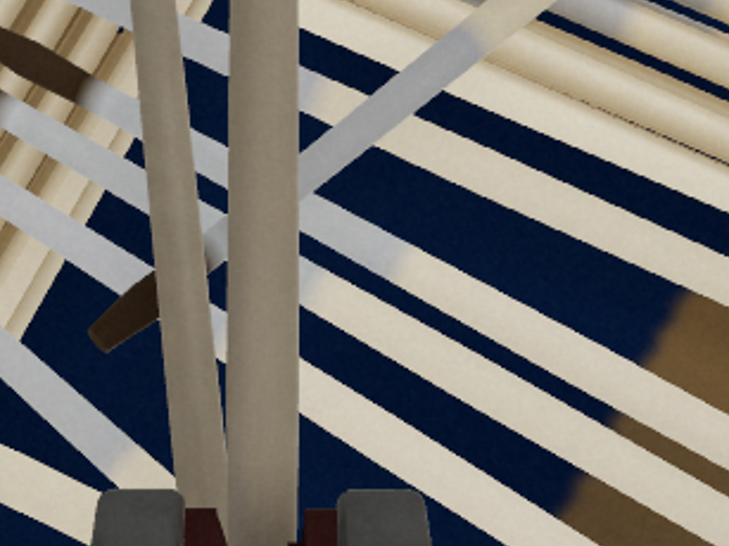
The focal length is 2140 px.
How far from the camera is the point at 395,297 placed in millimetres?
233

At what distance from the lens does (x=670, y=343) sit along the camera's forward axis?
0.234 meters

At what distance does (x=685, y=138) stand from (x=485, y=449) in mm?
39

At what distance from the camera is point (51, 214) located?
8.41 inches

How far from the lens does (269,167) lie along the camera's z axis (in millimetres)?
144

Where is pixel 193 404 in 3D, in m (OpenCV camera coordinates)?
(-0.015, 0.012, 0.193)

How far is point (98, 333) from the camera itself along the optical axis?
20.0 centimetres

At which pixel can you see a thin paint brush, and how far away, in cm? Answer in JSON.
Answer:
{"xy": [203, 416], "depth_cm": 19.2}

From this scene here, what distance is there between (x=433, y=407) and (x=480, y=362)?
0.059ft

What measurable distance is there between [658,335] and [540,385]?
0.015 metres

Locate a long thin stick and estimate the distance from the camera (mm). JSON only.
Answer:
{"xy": [675, 257], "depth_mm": 224}

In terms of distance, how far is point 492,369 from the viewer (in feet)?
0.694

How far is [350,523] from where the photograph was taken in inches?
5.13

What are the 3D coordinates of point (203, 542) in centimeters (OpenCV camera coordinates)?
(-1.0, 1.6, 12.9)

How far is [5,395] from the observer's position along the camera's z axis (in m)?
0.224

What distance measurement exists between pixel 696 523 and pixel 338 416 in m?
0.036
